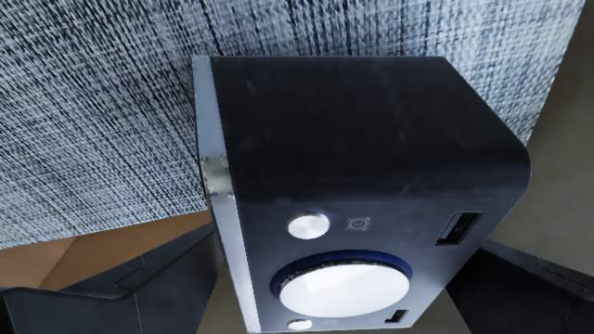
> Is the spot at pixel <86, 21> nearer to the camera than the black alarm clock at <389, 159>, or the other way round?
The black alarm clock at <389, 159>
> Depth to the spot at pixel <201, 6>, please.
9.7 centimetres
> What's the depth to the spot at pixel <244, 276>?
8.3 centimetres
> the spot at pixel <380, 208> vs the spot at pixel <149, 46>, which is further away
The spot at pixel <149, 46>
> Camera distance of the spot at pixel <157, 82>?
11.5 centimetres
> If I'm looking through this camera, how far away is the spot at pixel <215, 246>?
9.5 centimetres
